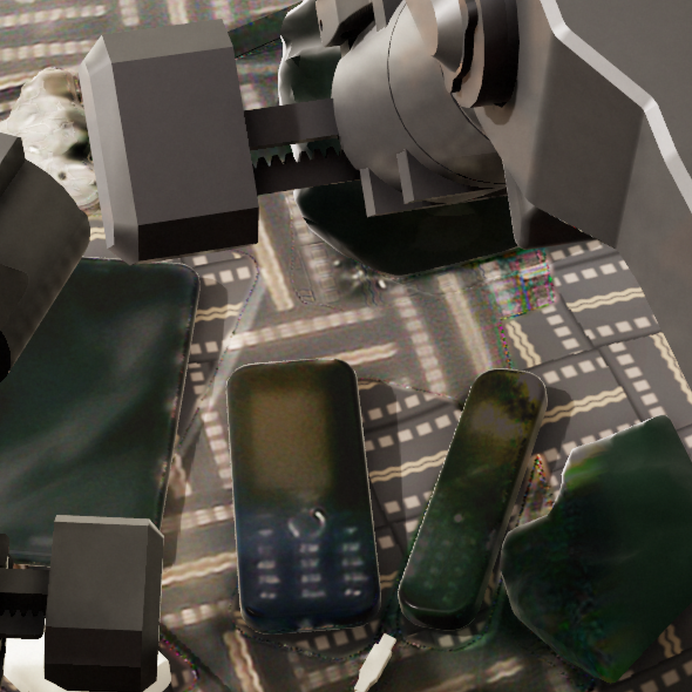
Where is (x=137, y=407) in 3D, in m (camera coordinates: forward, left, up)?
(0.976, 0.090, -0.027)

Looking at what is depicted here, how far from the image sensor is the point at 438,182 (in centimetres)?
57.4

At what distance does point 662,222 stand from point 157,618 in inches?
15.61

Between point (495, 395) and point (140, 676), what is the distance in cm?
25.4

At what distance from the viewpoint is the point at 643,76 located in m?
0.424

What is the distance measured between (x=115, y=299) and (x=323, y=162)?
0.399 m

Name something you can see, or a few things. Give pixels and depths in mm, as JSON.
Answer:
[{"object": "dark green flat polygon", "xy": [645, 523], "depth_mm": 910}, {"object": "dark keypad phone", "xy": [475, 474], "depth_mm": 944}]

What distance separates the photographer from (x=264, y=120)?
2.022 ft

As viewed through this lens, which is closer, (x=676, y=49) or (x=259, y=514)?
(x=676, y=49)

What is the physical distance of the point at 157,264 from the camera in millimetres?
1025

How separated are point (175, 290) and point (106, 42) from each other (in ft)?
1.352

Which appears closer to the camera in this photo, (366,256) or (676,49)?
(676,49)

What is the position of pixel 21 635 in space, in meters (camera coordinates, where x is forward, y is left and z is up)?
(0.780, 0.113, -0.100)

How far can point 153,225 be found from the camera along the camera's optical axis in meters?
0.603

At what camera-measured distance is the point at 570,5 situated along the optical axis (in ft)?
1.417

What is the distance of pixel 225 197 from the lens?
60.7 centimetres

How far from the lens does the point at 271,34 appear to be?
113.5 centimetres

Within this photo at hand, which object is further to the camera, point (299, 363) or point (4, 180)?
point (299, 363)
